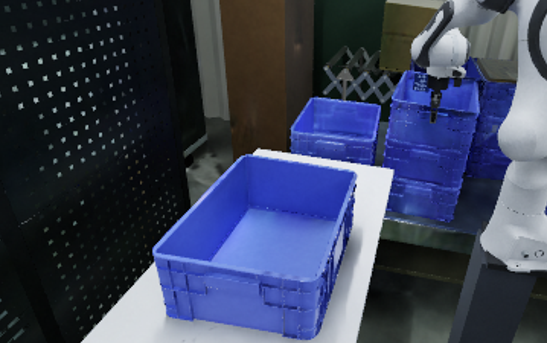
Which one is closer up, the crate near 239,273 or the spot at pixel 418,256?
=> The crate near 239,273
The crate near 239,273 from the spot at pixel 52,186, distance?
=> 0.58 meters
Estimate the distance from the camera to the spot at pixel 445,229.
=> 1.43 meters
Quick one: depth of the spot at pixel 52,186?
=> 1.14 meters
